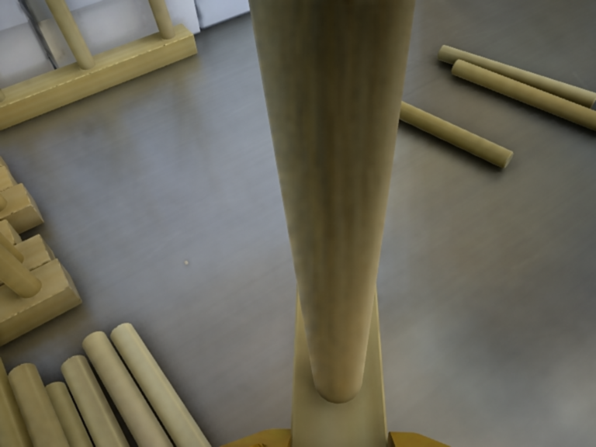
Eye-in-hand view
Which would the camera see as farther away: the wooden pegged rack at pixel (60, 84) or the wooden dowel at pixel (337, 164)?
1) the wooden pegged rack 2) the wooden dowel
1

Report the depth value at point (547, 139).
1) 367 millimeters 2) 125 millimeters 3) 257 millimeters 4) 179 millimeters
3

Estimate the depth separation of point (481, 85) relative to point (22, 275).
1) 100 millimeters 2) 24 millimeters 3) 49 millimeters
1

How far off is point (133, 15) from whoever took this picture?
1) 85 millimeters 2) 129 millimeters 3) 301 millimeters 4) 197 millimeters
3

